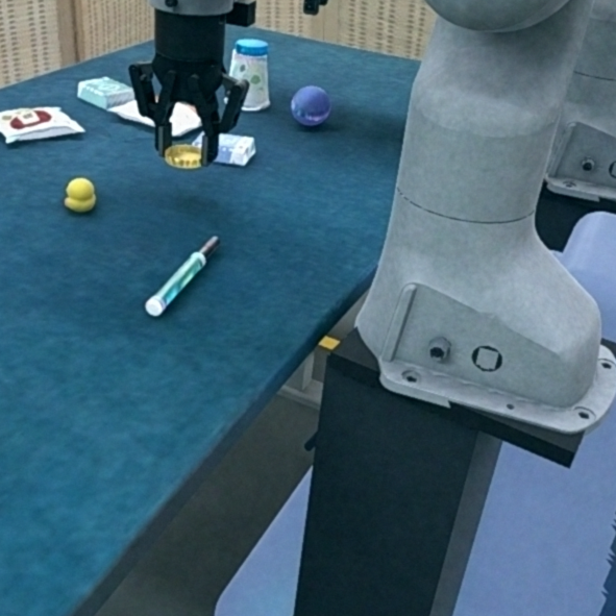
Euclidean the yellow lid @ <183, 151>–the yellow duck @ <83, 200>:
5.4 inches
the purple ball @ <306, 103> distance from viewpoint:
44.4 inches
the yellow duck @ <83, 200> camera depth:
33.6 inches
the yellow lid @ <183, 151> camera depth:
36.3 inches
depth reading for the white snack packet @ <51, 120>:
40.6 inches
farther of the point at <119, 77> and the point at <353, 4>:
The point at <353, 4>
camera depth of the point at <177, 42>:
31.4 inches
